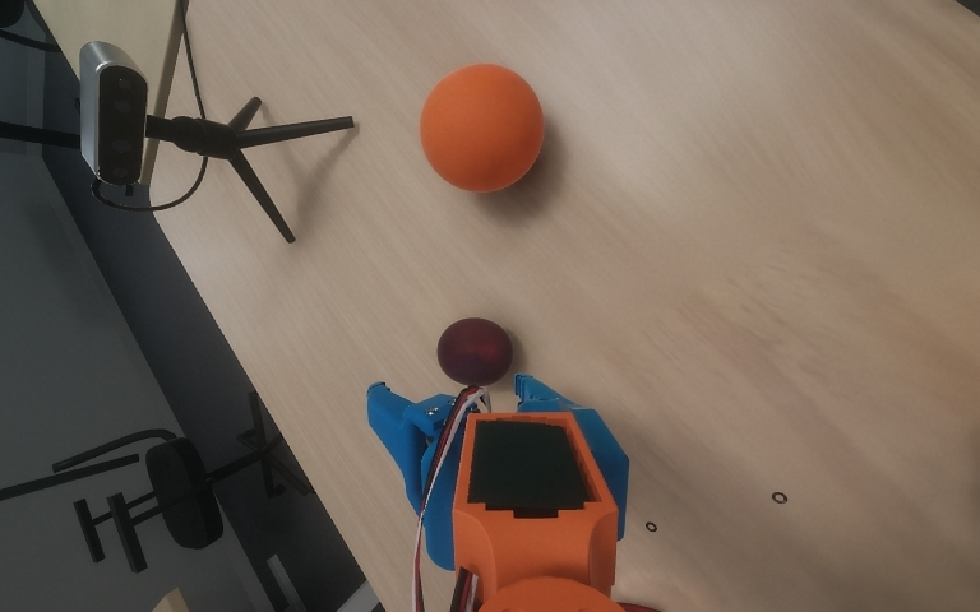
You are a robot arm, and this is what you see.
What planar nudge makes the fingers point straight at the surface at (655, 22)? right 4 inches / up 8 inches
How far to the left or right of where the gripper is pointing is the surface at (326, 483)? left 8 inches
up or down in the cam view to aim at the surface at (326, 483) down
What is the forward (approach-axis) distance from the jaw tips to the surface at (411, 263)? 4 inches
how far till the fingertips are even with the dark purple plum 1 inch
Work out how far the surface at (655, 22) is from the camera's viewpoint. 8 inches
For the next grasp on the surface at (411, 263), shift left or shift right? left
